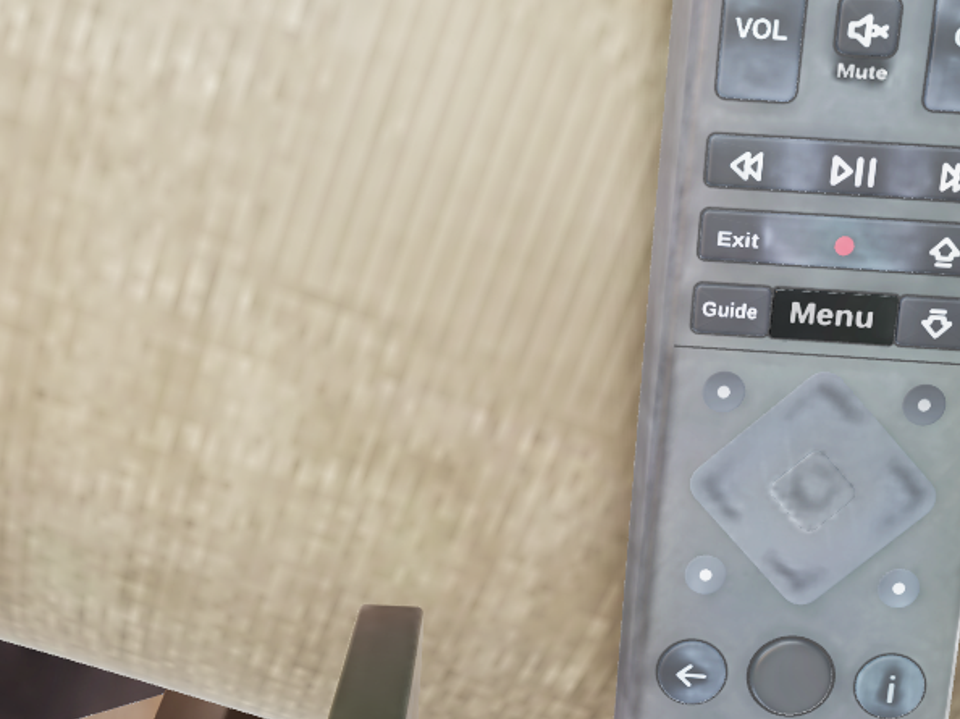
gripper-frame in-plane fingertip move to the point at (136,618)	left by 3.5 in, then down by 0.9 in
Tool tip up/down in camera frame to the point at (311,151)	up
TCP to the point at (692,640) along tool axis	1.0 in
